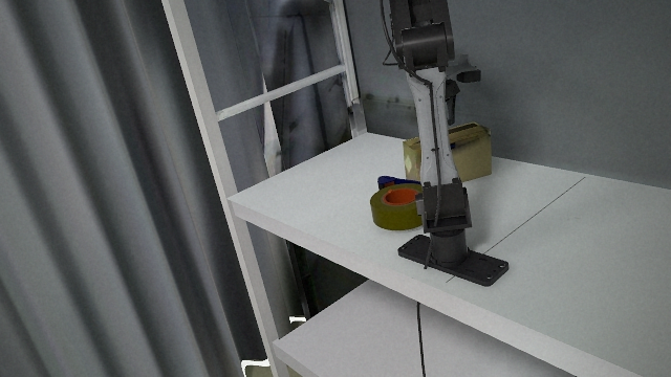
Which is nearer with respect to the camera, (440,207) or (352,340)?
(440,207)

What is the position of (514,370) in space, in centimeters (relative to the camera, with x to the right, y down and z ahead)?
(44.1, 44.8, 138.8)

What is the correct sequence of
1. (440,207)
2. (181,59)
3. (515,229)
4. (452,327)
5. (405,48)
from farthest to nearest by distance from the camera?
(452,327), (181,59), (515,229), (440,207), (405,48)

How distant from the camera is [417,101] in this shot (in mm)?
916

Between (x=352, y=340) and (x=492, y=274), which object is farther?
(x=352, y=340)

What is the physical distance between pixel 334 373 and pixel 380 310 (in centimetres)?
27.6

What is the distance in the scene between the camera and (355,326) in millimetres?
1653

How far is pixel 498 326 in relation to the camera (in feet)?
2.864

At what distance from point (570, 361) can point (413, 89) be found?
0.469m

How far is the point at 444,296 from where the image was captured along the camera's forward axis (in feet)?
3.107

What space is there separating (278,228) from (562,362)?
2.323 feet

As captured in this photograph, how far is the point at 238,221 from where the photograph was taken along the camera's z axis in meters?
1.501

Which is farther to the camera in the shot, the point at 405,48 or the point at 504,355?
the point at 504,355

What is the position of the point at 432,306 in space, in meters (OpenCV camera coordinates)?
(0.169, 0.206, 0.982)

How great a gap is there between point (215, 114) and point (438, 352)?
84.7 cm

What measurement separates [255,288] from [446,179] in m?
0.816

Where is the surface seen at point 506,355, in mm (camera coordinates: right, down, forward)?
(438, 427, 1437)

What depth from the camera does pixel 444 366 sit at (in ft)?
4.737

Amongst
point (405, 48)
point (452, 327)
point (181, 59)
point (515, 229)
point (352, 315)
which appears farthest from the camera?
point (352, 315)

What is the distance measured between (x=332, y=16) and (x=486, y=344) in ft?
3.258

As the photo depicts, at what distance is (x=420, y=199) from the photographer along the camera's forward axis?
38.18 inches

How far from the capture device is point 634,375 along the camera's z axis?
0.715 m

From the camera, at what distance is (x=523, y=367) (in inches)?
54.79
